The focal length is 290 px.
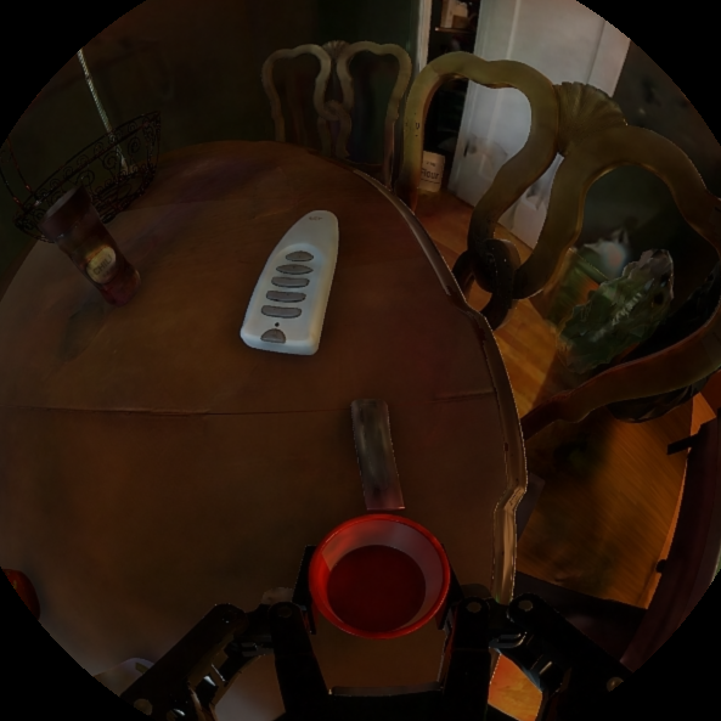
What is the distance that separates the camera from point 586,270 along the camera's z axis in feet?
4.05

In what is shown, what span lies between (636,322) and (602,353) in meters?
0.20

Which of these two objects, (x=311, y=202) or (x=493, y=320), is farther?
(x=493, y=320)

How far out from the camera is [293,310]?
166 mm

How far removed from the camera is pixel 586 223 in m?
1.06

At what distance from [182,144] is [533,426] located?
1713 millimetres

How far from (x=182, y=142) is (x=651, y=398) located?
2183 millimetres

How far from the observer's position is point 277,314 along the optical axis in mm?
166

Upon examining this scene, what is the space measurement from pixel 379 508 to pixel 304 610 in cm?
5.2

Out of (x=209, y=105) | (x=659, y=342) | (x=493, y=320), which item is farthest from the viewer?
(x=209, y=105)

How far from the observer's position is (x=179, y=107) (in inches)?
30.72

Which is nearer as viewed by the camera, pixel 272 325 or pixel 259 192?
pixel 272 325

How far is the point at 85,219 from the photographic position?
4.98 inches

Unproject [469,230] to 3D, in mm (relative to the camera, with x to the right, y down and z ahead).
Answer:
(144, -171, 333)

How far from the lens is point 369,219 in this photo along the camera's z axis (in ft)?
0.79

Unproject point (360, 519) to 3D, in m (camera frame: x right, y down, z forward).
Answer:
(0.000, 0.063, 0.102)

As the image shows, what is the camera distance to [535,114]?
0.18m
